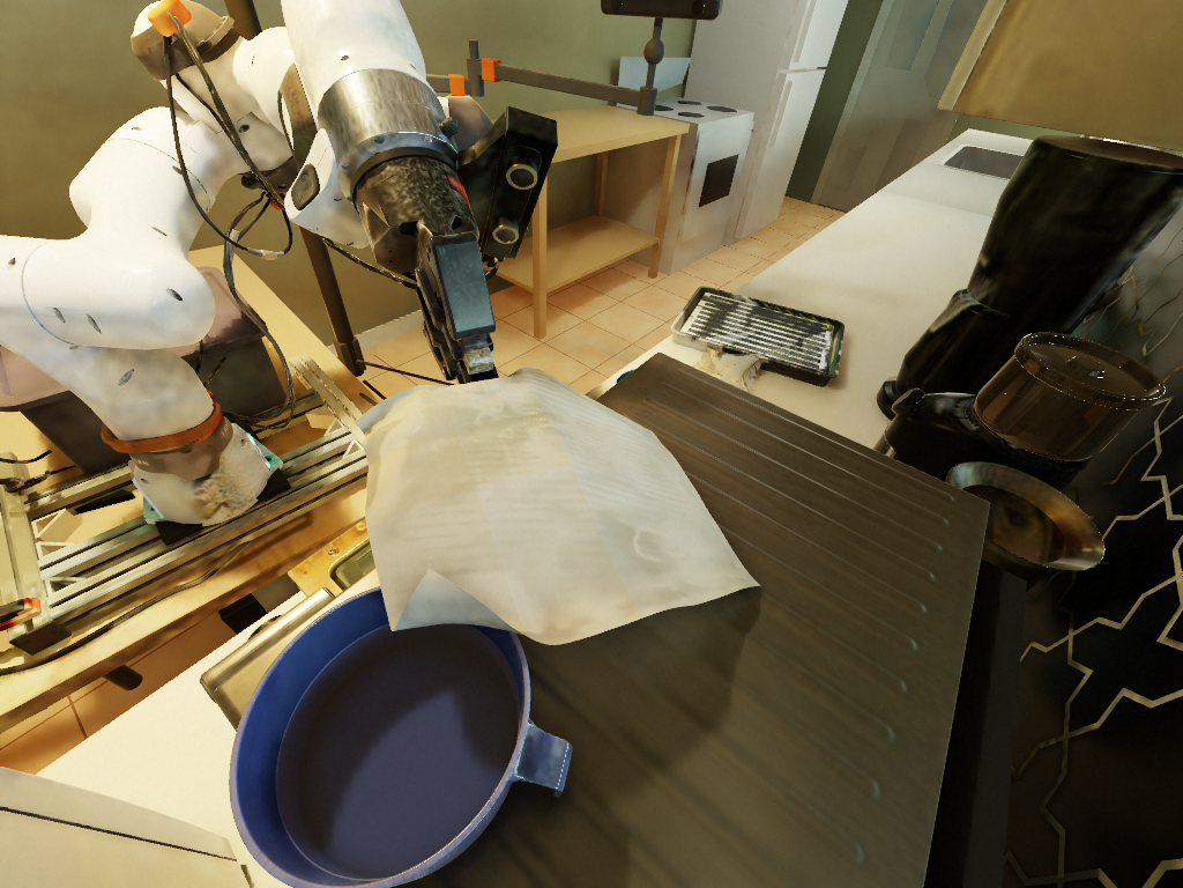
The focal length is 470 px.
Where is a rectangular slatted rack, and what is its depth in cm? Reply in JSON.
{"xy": [730, 331], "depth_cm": 97.5}
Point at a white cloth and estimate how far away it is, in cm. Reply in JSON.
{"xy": [451, 532], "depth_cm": 22.8}
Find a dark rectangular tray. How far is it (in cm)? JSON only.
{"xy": [832, 365], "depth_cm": 92.6}
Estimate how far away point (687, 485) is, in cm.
32.7
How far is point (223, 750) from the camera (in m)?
0.42
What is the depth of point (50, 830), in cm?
21.4
